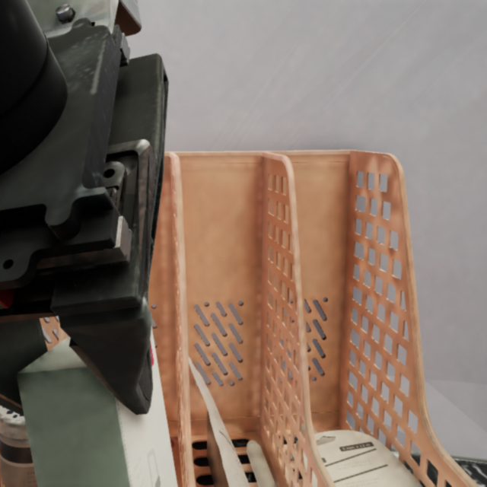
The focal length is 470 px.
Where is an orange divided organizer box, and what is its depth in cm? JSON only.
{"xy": [252, 202], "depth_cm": 42.7}
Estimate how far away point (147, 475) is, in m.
0.174
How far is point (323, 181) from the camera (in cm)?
42.9
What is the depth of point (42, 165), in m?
0.109
